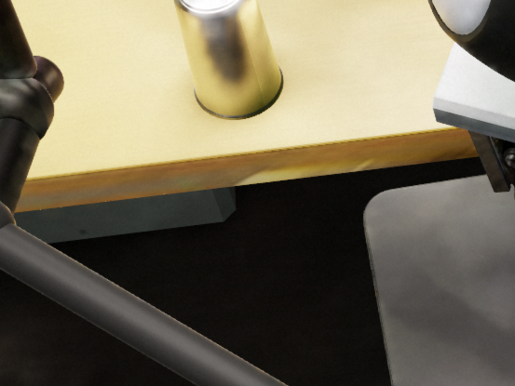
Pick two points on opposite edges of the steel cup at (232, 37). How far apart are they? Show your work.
Real span ≈ 5.6 cm
Edges: (186, 54), (265, 27)
Span in pixels = √((265 − 186)² + (54 − 27)²) = 83 px
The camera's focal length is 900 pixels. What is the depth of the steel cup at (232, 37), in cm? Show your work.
Distance from the camera = focal length × real span / span in pixels = 900 × 5.6 / 83 = 60.7 cm
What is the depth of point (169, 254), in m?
1.454
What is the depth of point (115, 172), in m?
0.622
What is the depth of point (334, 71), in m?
0.652
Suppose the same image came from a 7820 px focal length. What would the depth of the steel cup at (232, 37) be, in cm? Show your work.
Distance from the camera = focal length × real span / span in pixels = 7820 × 5.6 / 83 = 527.6 cm
